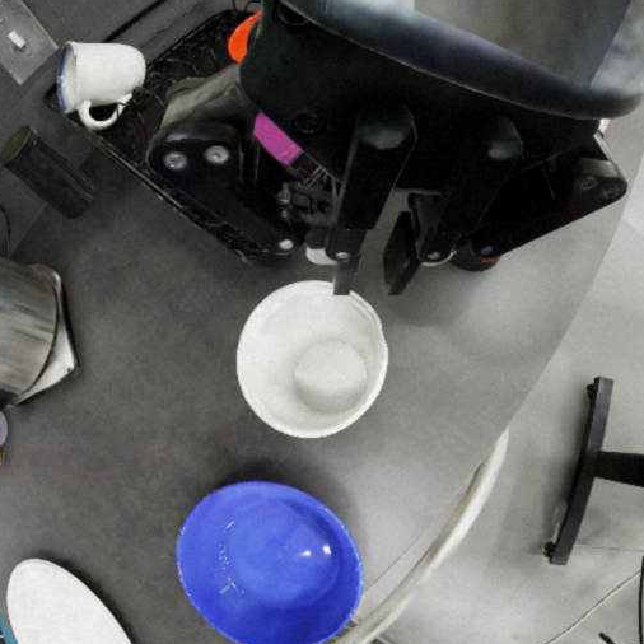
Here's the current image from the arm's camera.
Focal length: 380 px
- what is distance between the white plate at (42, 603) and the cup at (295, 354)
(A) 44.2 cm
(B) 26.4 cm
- (A) 44.2 cm
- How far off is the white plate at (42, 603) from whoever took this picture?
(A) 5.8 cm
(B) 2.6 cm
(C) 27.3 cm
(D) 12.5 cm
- (C) 27.3 cm
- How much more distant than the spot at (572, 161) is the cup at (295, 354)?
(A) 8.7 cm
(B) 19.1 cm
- (B) 19.1 cm
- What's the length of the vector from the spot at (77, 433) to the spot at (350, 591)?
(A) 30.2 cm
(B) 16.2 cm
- (A) 30.2 cm
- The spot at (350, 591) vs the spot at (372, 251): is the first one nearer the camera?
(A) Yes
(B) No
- (A) Yes
